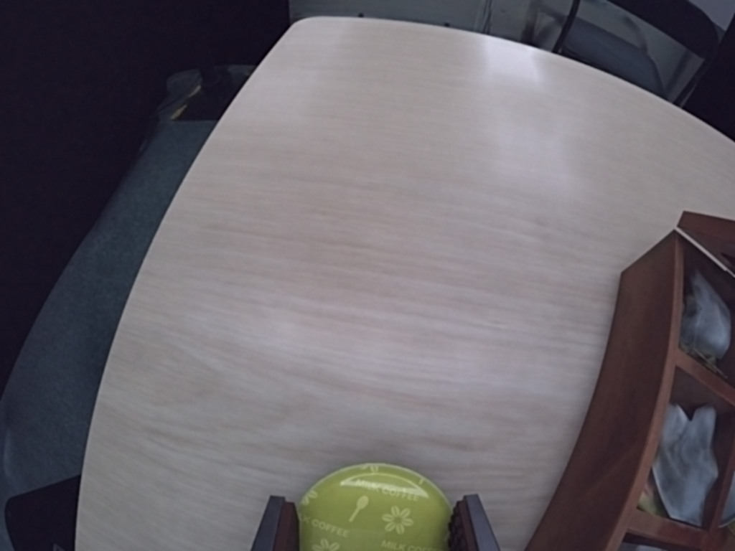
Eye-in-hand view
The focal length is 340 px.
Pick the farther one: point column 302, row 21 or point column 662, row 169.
point column 302, row 21
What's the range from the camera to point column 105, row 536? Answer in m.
0.10
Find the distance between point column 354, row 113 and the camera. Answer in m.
0.21
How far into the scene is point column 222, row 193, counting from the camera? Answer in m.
0.18
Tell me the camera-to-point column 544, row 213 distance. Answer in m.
0.18
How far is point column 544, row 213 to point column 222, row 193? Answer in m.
0.19
